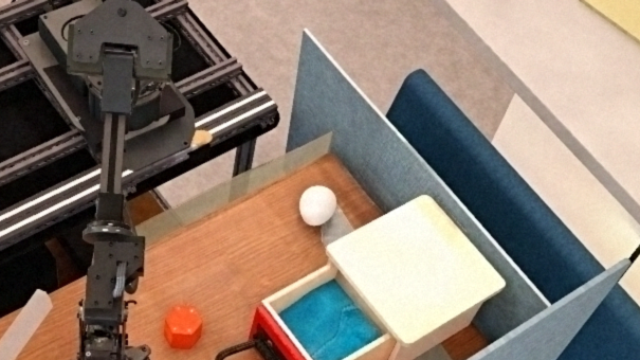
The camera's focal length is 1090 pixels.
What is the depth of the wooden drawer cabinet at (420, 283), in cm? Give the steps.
True span ≈ 17.1 cm
Edges: (384, 215), (449, 337)
Span in the image = √((449 - 384)² + (337 - 215)²) = 138 px
Depth = focal length × true span / span in the image = 1090 × 17.1 / 138 = 135.1 cm
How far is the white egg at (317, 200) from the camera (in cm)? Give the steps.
True span ≈ 5.0 cm
Edges: (317, 186), (317, 225)
Span in the image = 225 - 186 = 39 px
Depth = focal length × true span / span in the image = 1090 × 5.0 / 39 = 139.7 cm
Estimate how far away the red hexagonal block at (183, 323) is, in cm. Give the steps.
True span ≈ 5.3 cm
Edges: (183, 304), (183, 349)
Span in the image = 349 - 304 = 45 px
Depth = focal length × true span / span in the image = 1090 × 5.3 / 45 = 128.4 cm
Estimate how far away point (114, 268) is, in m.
1.012
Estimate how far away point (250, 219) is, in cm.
139.2
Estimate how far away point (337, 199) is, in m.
1.429
